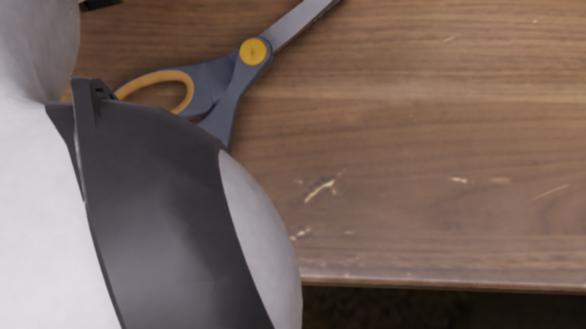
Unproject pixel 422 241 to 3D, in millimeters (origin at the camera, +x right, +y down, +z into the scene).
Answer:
(75, 45, 1223)

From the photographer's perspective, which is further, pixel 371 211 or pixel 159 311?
pixel 371 211

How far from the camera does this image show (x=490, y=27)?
1237mm

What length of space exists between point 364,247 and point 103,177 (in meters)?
0.627

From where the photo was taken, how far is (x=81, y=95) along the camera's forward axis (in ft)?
2.092

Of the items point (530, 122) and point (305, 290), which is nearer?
point (530, 122)

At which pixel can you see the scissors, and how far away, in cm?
[209,81], 124.9 cm

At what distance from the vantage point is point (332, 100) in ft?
4.091

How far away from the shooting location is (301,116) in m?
1.249

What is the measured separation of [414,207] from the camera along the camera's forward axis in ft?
4.025

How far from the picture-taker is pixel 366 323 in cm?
210.3

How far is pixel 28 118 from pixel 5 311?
7.3cm

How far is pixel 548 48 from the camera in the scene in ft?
4.029

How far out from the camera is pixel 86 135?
2.050 feet

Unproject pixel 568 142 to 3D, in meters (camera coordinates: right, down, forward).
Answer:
(0.159, -0.013, 1.216)

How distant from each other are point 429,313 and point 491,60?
34.86 inches

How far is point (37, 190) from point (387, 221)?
62.7 cm

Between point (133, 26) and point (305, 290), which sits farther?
point (305, 290)
